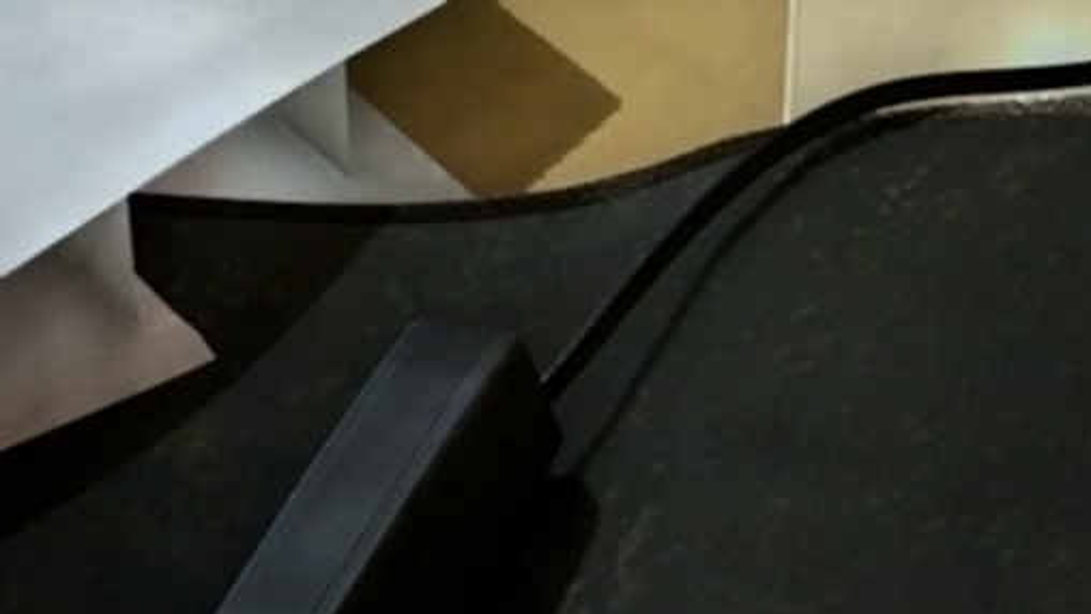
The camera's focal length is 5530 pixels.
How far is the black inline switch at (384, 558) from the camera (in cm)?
64.1
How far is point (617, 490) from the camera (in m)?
0.62
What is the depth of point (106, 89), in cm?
65.1
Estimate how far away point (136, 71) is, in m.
0.65
